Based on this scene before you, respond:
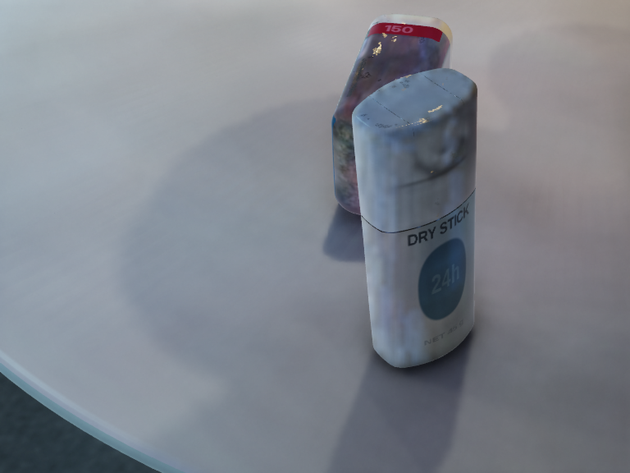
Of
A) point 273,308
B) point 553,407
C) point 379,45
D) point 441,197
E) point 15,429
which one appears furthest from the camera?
point 15,429

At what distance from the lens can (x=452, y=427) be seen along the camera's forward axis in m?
0.418

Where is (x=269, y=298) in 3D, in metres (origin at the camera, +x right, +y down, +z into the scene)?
(-0.020, 0.027, 0.481)

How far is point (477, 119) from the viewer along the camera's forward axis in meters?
0.568

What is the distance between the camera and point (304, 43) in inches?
25.29

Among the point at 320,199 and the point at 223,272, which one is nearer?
the point at 223,272

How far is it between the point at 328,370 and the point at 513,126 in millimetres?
186

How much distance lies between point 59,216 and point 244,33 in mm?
183

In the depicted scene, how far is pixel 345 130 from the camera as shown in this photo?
1.575 feet

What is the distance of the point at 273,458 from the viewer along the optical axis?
415 mm

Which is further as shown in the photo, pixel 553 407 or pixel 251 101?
pixel 251 101

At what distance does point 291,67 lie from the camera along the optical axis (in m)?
0.623

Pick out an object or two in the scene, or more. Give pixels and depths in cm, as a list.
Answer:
- long white container (439,314): 42.9 cm

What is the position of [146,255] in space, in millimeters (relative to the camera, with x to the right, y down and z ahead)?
(-79, 9, 511)

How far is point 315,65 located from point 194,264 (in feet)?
0.564

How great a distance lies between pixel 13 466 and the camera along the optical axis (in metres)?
1.756

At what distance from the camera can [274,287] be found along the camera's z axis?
19.15 inches

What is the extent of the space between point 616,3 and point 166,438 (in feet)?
1.266
